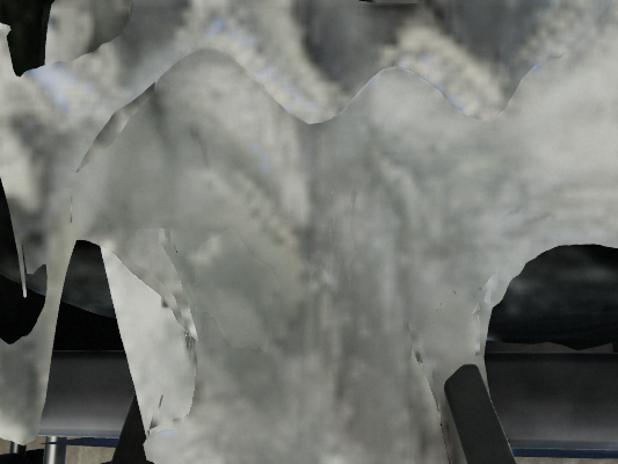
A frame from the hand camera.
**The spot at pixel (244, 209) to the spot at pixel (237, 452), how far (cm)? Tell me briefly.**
3.6 cm

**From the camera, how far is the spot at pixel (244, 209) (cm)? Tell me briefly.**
10.2 cm, roughly.

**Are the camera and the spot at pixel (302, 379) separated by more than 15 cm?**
no

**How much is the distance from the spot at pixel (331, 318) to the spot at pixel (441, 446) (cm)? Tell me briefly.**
They're about 2.9 cm apart.

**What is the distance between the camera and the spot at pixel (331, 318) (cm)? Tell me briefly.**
Its depth is about 9.4 cm.

